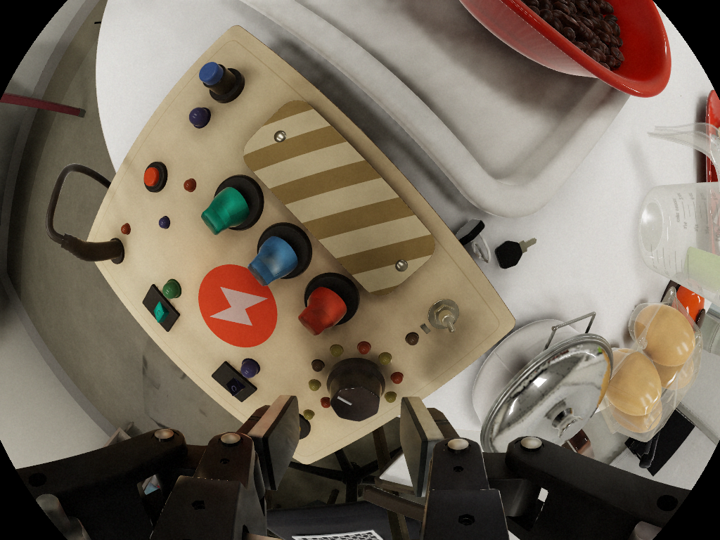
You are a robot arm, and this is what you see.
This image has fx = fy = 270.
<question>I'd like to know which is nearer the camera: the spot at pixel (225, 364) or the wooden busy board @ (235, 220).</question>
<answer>the wooden busy board @ (235, 220)</answer>
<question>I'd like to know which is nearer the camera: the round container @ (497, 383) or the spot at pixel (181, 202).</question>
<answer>the spot at pixel (181, 202)</answer>
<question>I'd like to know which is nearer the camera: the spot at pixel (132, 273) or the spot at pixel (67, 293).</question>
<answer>the spot at pixel (132, 273)</answer>
